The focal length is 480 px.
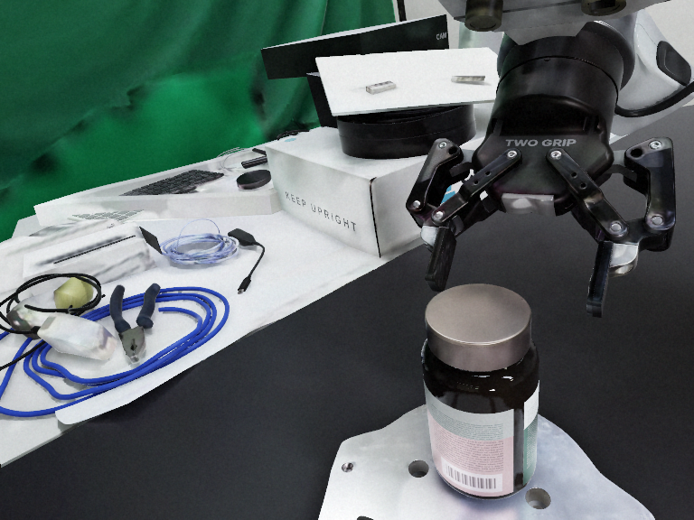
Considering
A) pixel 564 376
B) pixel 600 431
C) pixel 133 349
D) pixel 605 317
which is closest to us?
pixel 600 431

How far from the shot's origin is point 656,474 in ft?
1.007

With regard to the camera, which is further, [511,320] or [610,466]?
[610,466]

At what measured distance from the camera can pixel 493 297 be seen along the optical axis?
26.3 cm

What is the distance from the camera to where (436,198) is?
0.343 metres

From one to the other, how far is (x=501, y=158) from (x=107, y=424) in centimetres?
39.4

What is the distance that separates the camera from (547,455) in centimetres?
30.6

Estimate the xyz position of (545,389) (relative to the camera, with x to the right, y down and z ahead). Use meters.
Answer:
(0.157, 0.103, 0.382)

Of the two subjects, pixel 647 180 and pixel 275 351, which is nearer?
pixel 647 180

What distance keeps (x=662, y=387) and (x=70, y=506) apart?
45.3 cm

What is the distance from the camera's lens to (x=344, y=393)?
0.415 m

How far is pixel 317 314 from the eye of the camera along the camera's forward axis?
52.6 centimetres

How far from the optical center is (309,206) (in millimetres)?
787

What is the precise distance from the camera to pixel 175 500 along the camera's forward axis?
1.142ft

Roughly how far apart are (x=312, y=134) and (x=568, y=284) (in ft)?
1.756

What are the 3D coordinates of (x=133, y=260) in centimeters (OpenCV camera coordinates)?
(-33.3, 0.1, 75.2)

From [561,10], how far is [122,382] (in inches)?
19.74
